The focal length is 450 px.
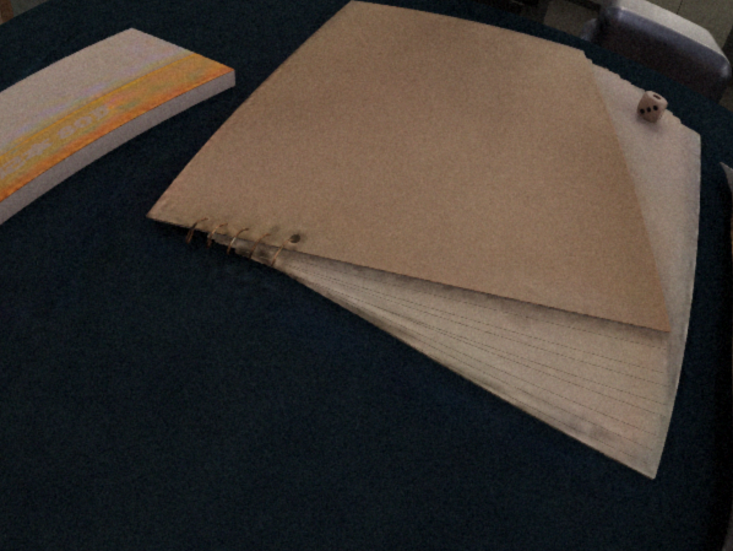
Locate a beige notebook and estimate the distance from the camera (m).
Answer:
(483, 120), 0.229 m

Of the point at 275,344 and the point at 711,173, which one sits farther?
the point at 711,173

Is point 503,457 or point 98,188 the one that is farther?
point 98,188

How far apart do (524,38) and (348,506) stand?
1.184 ft

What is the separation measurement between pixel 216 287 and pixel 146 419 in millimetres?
54

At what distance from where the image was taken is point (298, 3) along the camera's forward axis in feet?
1.17

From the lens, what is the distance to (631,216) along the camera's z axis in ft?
0.62

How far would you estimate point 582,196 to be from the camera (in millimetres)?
195

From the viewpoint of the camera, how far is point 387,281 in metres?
0.16

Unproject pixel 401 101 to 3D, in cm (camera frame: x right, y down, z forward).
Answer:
(1.8, -9.5, 23.5)

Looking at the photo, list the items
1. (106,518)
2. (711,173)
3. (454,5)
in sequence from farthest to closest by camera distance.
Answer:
(454,5), (711,173), (106,518)

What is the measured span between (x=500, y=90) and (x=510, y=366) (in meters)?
0.19

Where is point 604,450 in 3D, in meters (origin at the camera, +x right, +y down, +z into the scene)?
(0.076, 0.058, 0.125)

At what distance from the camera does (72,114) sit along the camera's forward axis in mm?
210

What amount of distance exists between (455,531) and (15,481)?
13.8cm

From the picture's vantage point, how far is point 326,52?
10.67 inches

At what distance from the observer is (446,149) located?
208 millimetres

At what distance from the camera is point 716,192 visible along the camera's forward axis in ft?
0.74
